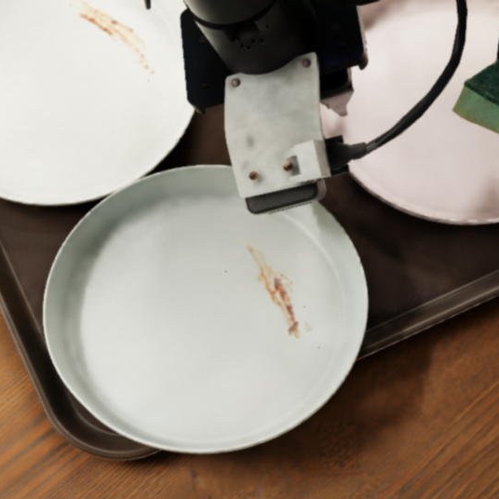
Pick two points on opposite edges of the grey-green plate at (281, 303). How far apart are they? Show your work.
Actual size ≈ 18.4 cm
Edges: (57, 252), (349, 371)
Apparent size = √((349 - 57)² + (371 - 252)²) = 315 px
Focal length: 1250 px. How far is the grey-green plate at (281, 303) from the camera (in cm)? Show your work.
Distance = focal length · actual size / apparent size = 1250 · 18.4 / 315 = 73.0 cm
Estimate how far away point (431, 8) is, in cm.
81.9
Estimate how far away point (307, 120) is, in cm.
66.9
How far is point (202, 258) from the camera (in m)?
0.748
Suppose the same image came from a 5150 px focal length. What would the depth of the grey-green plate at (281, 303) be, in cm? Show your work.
Distance = focal length · actual size / apparent size = 5150 · 18.4 / 315 = 300.8 cm
